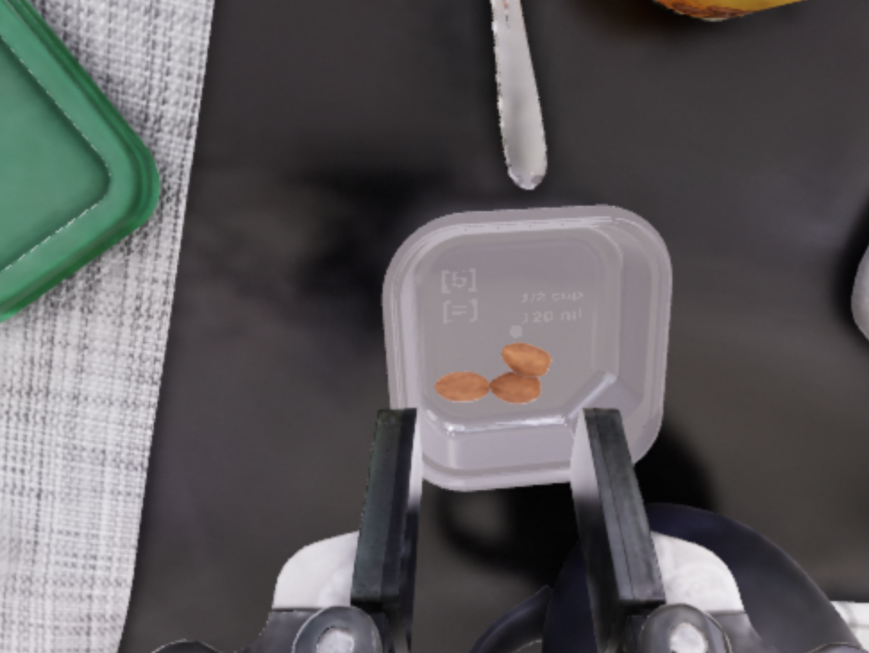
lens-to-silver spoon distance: 21.3 centimeters
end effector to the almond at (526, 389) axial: 7.9 centimeters
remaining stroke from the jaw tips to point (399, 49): 12.8 centimeters
